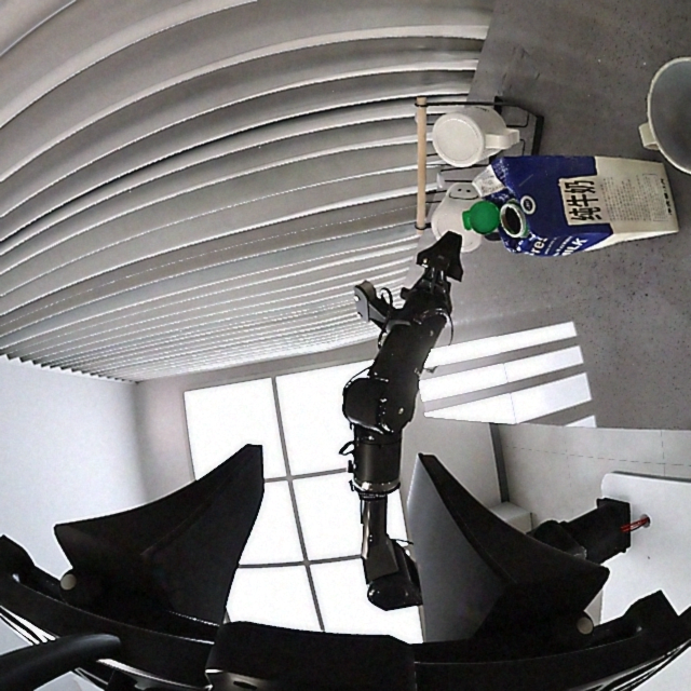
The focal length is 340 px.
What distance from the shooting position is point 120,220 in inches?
29.49

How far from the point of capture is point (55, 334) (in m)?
1.290

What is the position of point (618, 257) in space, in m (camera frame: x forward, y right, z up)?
(0.310, 0.325, 0.105)

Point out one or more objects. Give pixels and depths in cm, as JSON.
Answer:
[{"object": "white ribbed mug", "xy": [487, 138], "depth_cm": 35.4}, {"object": "black wire cup rack", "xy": [499, 100], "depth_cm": 44.3}]

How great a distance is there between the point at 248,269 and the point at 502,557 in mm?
1202

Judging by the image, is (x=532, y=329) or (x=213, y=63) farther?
(x=532, y=329)

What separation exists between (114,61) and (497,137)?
642 mm

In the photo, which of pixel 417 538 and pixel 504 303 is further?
pixel 504 303

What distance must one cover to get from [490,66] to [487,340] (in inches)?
23.76

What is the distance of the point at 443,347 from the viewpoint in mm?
1185

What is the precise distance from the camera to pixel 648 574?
308mm

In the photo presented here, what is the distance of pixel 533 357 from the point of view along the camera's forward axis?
1.871ft

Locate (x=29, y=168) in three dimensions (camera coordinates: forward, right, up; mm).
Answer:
(467, -715, 399)

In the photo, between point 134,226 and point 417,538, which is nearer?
point 417,538

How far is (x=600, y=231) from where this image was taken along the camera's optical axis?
0.212 meters

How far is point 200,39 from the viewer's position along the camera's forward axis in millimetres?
362

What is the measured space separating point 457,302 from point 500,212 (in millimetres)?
727

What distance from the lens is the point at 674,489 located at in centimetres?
29.1
